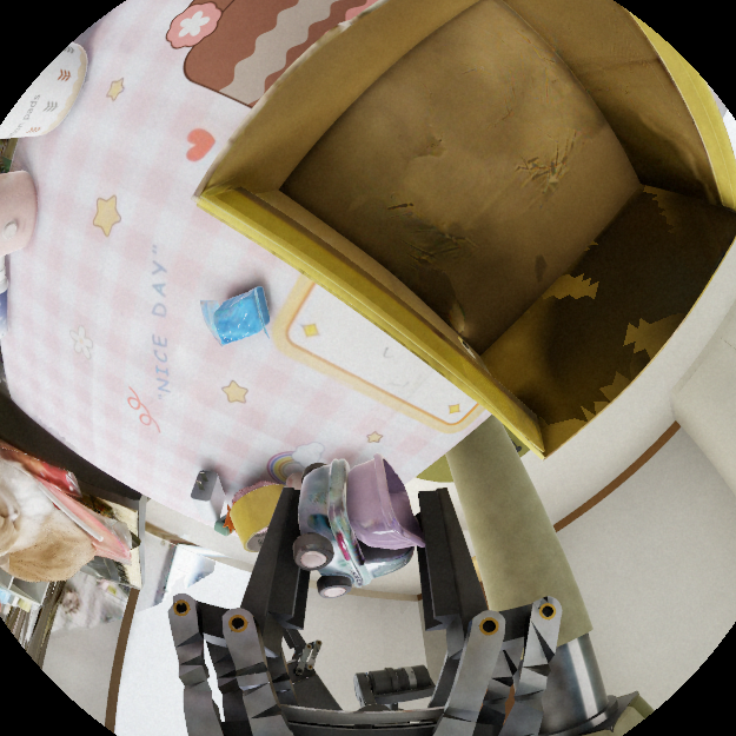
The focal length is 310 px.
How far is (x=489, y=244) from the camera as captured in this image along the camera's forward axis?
7.81 inches

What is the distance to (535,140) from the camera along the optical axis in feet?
0.503

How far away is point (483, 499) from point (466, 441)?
147mm

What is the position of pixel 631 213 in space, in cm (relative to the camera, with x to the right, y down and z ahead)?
(21.9, -12.9, 16.3)

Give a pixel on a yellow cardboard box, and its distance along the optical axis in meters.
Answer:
[464,186], 0.176 meters

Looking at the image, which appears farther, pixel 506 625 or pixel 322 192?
pixel 322 192

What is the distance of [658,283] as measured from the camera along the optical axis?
0.130m

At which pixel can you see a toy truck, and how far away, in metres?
[383,537], 0.090 metres

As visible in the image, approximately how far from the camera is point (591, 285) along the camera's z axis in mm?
180

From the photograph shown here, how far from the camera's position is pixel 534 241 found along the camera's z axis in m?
0.197

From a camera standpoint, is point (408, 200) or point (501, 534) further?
point (501, 534)

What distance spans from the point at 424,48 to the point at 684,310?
23.1 cm

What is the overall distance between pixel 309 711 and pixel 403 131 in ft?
0.881

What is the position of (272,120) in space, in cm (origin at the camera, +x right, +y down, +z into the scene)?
(-3.3, -8.6, 7.8)

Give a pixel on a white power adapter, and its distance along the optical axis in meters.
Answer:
(207, 509), 0.294 meters

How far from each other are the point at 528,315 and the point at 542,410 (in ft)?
0.294

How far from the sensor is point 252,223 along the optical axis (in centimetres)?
9.0

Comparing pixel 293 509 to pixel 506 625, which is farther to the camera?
pixel 293 509

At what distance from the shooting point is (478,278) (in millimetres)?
213

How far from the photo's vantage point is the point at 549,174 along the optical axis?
0.167 meters
